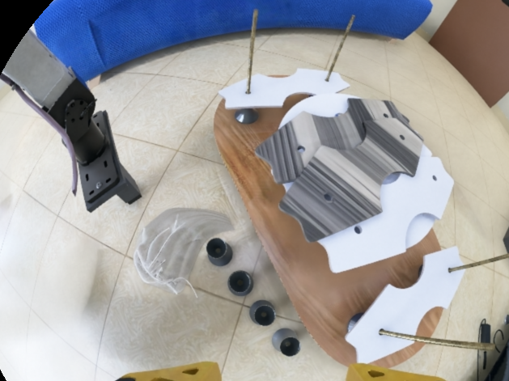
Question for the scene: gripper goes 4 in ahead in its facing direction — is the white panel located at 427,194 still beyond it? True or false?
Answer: True.
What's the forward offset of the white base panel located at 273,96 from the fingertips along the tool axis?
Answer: 14.6 in.
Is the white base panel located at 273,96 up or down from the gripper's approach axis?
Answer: Up.
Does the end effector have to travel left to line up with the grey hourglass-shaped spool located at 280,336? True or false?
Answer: True.
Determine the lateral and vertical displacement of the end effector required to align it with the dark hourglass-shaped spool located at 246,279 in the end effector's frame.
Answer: Left: 2.8 in; down: 4.3 in.
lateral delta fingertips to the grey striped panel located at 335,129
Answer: Right: 2.8 in.
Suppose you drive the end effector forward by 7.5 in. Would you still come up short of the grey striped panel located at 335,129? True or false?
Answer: True.
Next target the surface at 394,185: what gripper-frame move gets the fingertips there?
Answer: Right: 6.0 in; up: 2.5 in; forward: 9.0 in.
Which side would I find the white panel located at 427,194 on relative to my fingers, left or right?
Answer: Right.
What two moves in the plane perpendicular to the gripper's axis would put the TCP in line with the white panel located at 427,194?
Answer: Right: 8.6 in; up: 2.1 in.
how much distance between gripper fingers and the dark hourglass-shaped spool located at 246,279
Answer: 12.7 in.
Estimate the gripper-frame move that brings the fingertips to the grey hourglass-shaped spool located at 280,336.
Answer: Left: 0.5 in; down: 9.2 in; forward: 11.1 in.
